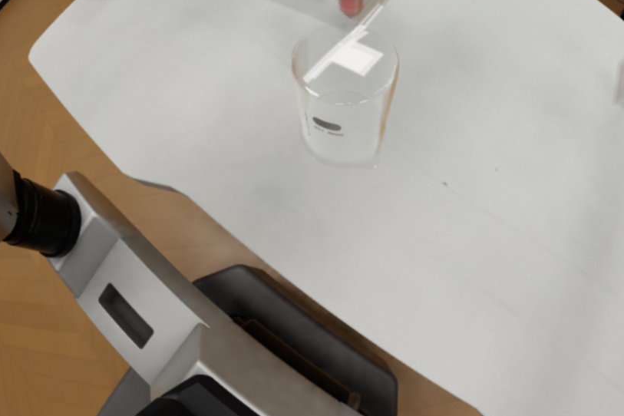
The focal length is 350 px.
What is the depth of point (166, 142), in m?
0.31
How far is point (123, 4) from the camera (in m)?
0.37
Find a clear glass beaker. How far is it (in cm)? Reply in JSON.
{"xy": [354, 120], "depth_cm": 21.8}
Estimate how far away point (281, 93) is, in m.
0.32
